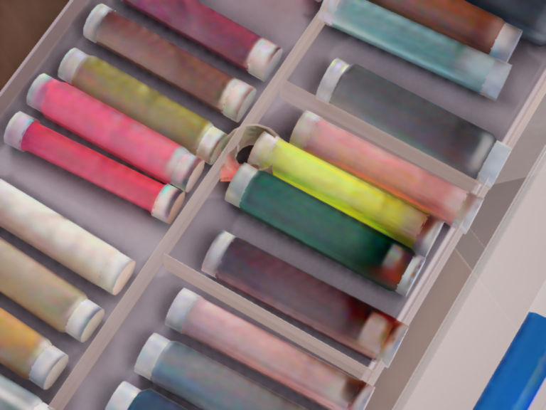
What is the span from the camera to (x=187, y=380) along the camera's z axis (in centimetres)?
38.7

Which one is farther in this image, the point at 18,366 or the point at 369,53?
the point at 369,53

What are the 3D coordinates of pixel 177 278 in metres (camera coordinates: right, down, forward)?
(-0.031, 0.024, 0.411)

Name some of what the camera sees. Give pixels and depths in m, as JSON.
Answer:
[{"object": "pink spool", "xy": [175, 163], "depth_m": 0.414}, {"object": "red spool", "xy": [101, 166], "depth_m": 0.414}, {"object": "dark green spool", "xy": [301, 218], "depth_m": 0.405}, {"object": "teal spool", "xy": [461, 62], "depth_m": 0.428}]

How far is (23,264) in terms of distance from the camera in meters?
0.400

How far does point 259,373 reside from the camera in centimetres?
40.0

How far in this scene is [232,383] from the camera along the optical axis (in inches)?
15.22

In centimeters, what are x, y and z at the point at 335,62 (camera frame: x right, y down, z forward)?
(2.1, -4.8, 42.5)

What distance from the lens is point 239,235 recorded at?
1.367ft

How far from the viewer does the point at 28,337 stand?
39.2 centimetres

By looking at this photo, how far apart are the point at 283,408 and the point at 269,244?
2.30 inches

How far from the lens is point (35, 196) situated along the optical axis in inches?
16.58

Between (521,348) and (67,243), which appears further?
(67,243)

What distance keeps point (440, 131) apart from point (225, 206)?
2.98 inches

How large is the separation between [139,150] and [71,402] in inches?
3.33

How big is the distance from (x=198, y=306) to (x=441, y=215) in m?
0.085

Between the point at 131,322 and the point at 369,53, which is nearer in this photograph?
the point at 131,322

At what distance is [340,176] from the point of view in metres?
0.412
